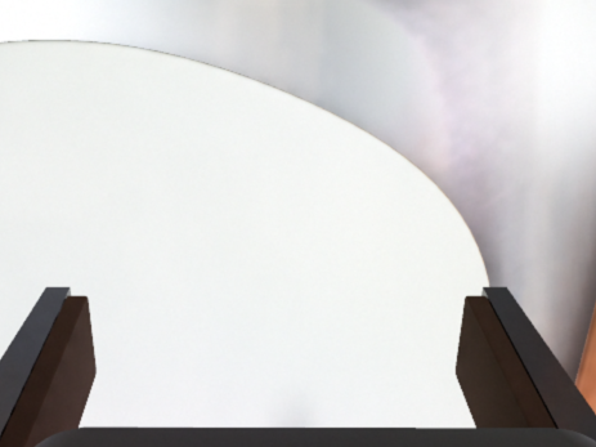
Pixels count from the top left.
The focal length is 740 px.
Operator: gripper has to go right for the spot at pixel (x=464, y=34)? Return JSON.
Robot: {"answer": true}
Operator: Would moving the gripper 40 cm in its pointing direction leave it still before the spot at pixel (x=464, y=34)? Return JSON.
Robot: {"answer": false}
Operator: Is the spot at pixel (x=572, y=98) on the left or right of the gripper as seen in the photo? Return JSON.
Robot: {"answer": "right"}
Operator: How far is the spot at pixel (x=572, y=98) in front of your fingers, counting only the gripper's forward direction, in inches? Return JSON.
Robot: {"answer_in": 8.3}
